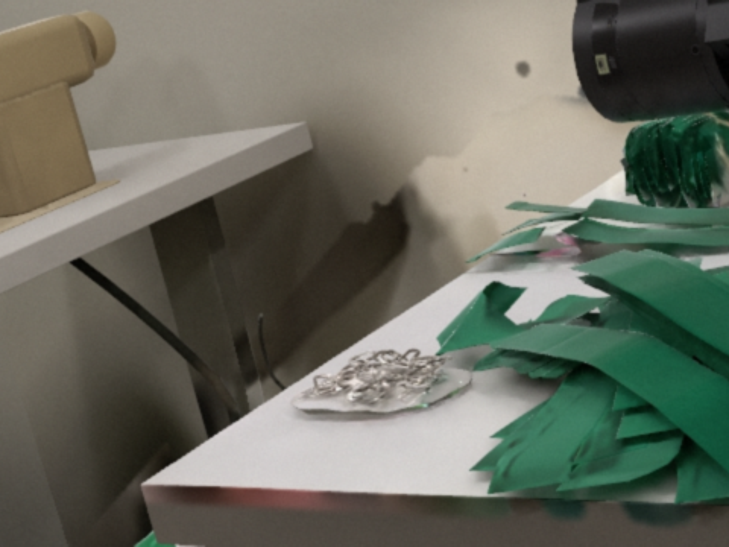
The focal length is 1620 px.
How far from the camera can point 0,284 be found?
1758 mm

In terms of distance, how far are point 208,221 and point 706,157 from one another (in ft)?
3.810

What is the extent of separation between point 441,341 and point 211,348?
4.346ft

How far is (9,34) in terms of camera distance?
201.7cm

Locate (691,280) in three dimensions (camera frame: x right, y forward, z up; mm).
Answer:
(172, 853, -4)

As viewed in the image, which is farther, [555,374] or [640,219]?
[640,219]

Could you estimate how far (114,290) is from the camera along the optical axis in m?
2.008

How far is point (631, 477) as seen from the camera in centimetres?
73.6

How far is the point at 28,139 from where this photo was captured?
201.4cm

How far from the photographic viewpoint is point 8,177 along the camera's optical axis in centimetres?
199.5

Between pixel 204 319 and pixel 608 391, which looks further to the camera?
pixel 204 319

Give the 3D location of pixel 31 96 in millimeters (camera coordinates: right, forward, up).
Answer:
(-418, 2023, 222)

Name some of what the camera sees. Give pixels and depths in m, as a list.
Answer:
- long green strip [726, 222]: 1.129 m
- green fabric strip [705, 321]: 0.806 m

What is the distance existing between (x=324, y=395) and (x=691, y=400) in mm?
269

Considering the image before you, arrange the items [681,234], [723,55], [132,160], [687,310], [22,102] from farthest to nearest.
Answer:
[132,160] → [22,102] → [681,234] → [687,310] → [723,55]

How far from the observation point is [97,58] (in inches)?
84.08

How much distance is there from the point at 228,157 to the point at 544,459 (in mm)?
1329

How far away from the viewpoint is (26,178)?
79.07 inches
